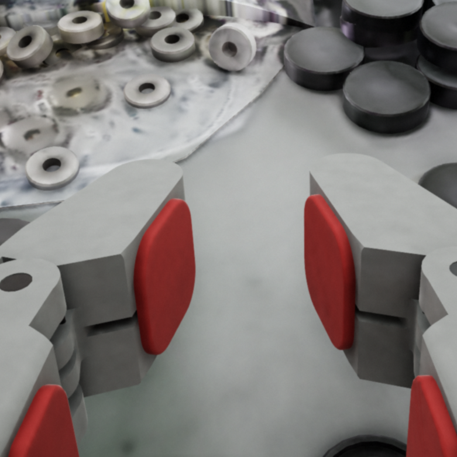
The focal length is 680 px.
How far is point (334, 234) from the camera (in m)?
0.14
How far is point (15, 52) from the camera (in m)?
0.29
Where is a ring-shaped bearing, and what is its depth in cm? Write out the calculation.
Location: (133, 100)
Edges: (123, 91), (170, 91)
Size in pixels = 170 − 123 = 47 px
Actual size ≈ 1.9 cm
Distance from the camera = focal length × actual size ÷ size in pixels = 680 × 1.9 ÷ 47 = 27.5 cm
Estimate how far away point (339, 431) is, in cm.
18.2
